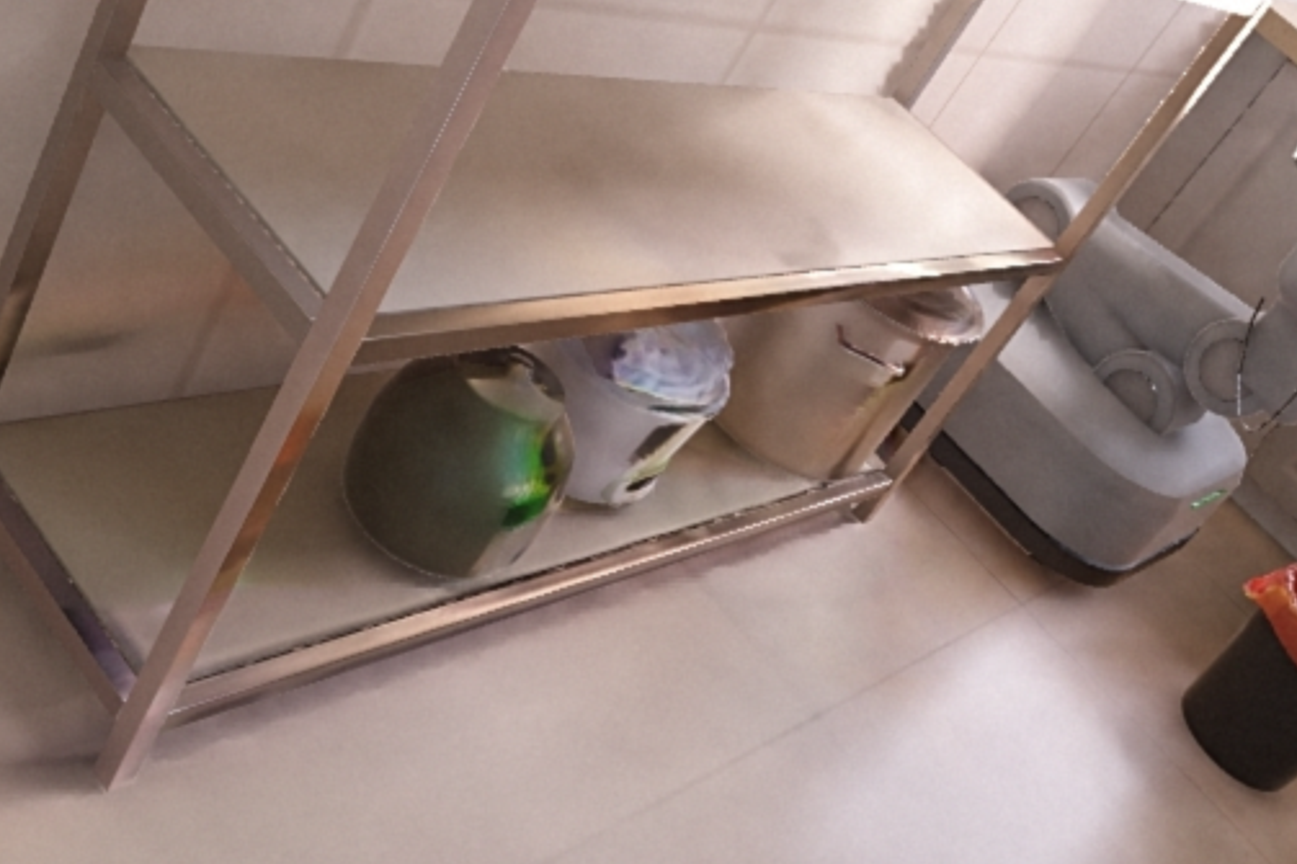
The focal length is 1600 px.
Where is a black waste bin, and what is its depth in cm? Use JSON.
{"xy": [1287, 710], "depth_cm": 234.2}
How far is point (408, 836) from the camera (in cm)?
150.8
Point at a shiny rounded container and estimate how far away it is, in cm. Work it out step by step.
Position in the image: (439, 434)
Endpoints: (394, 559), (531, 353)
Size in the image = √((531 - 394)² + (559 - 353)²) = 247 px
Real size ≈ 24.9 cm
Distance = focal length × real size / size in the image = 1600 × 24.9 / 247 = 161.3 cm
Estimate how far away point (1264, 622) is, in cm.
238.1
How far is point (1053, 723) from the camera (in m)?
2.268
